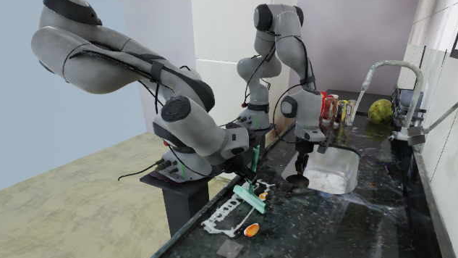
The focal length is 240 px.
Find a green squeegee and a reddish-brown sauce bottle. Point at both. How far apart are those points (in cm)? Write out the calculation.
Green squeegee: at (263, 209), depth ~ 74.7 cm
Reddish-brown sauce bottle: at (328, 114), depth ~ 154.3 cm
Gap across the image ~ 59.8 cm
Depth gap = 154.3 - 74.7 = 79.6 cm
Distance = sqrt(gap across the image**2 + depth gap**2) = sqrt(59.8**2 + 79.6**2) = 99.6 cm
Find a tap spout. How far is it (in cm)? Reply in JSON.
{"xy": [406, 124], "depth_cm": 87.5}
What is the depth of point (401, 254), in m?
0.631
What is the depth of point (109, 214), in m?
2.156
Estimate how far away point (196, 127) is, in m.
0.511
